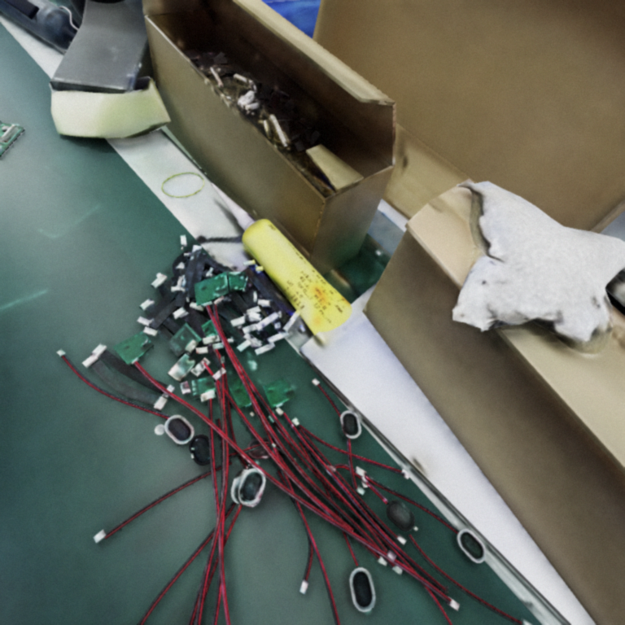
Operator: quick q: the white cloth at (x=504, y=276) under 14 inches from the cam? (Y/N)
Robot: Y
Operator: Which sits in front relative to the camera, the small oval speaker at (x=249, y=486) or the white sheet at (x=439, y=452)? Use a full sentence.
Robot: In the comparison between the small oval speaker at (x=249, y=486) and the white sheet at (x=439, y=452), the closer to the camera is the small oval speaker.
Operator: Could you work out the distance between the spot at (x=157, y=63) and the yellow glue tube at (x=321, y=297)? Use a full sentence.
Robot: From the spot at (x=157, y=63) to the yellow glue tube at (x=321, y=297) it is 10.9 inches.
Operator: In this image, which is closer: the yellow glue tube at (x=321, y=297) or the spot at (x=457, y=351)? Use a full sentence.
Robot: For the yellow glue tube at (x=321, y=297) versus the spot at (x=457, y=351), closer to the camera is the spot at (x=457, y=351).
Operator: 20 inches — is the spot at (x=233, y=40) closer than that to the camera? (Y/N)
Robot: Y
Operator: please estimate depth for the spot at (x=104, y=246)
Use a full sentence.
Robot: The estimated depth of the spot at (x=104, y=246) from the camera is 10.9 inches.
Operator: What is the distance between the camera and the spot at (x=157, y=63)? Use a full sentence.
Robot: The spot at (x=157, y=63) is at a depth of 13.9 inches.
